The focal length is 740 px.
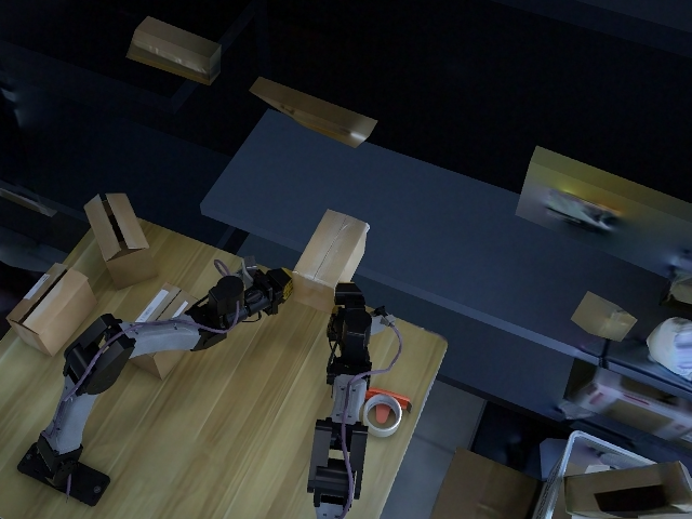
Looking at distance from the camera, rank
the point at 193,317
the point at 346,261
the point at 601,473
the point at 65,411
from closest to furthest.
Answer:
the point at 65,411, the point at 193,317, the point at 346,261, the point at 601,473

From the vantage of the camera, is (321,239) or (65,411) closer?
(65,411)

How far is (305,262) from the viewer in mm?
1636

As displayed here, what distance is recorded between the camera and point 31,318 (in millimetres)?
1677

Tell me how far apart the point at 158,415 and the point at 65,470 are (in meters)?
0.243

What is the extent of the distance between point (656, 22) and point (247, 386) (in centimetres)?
115.6

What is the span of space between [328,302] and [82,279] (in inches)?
23.33

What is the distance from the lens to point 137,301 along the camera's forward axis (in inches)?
73.61

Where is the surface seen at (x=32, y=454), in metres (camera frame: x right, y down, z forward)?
(-0.688, 0.429, 1.628)

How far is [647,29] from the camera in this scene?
108.7 centimetres

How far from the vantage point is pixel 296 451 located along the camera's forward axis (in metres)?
1.662

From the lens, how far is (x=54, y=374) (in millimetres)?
1749

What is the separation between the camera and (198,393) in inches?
68.27

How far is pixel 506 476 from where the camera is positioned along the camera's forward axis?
206.0 centimetres

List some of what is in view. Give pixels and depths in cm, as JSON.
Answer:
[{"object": "brown box", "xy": [336, 230], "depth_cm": 168.1}, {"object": "tape roll", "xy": [381, 396], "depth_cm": 168.6}]

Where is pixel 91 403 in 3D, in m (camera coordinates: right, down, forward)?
(-0.497, 0.282, 1.445)

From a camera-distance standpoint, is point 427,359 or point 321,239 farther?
point 427,359

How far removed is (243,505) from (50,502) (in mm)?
413
